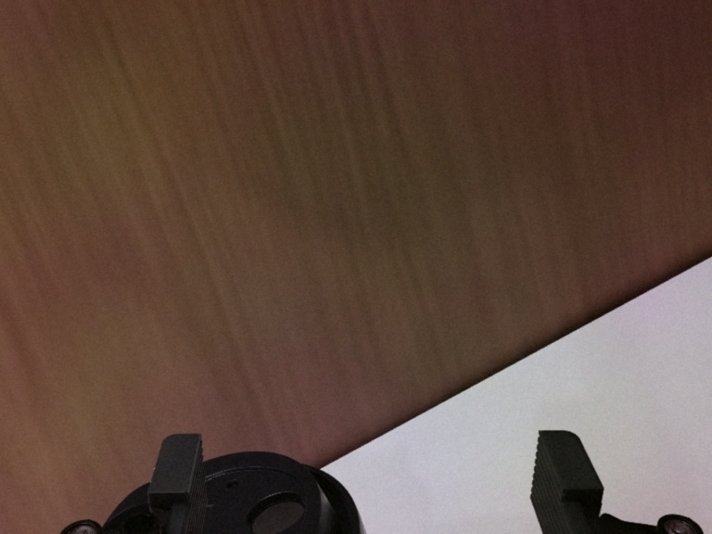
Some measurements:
What depth does the camera see point column 646, row 378 at, in mm? Answer: About 432mm.
Next: depth of point column 642, row 500 minus depth of point column 556, row 483. [mm] Answer: About 197mm.
does point column 141, row 502 exceed 600mm in distance from the camera
Answer yes or no. Answer: No.
Tell me how far into the scene point column 591, row 432 sits, measured from the camera. [mm] Answer: About 403mm.
Where along the depth axis is point column 585, row 354, counting from the camera, in mm? Answer: About 467mm.
